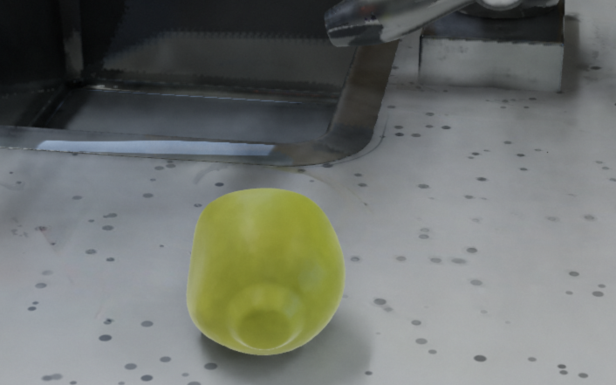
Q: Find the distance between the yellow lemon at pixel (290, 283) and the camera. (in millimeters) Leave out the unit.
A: 379
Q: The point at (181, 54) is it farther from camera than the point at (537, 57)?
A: Yes.
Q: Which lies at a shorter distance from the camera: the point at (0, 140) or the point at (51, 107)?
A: point at (0, 140)
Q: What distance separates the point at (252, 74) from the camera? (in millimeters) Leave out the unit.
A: 747
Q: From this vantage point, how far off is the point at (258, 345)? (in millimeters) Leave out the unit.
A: 379
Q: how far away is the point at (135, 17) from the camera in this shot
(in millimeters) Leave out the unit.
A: 746
